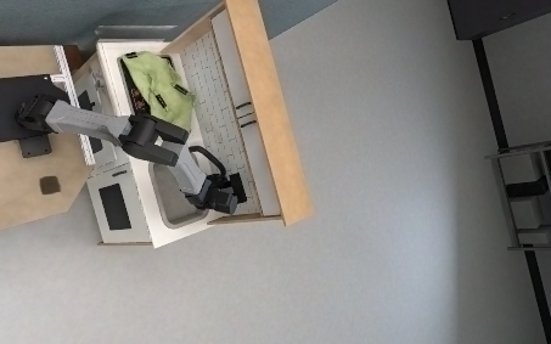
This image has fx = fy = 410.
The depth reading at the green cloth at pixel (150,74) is 4.4 ft.
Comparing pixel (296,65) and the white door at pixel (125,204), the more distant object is pixel (296,65).
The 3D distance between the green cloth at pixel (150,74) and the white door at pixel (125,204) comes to 1.4 ft.
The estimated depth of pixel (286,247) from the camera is 7.7 ft.
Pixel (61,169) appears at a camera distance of 3.6 ft.
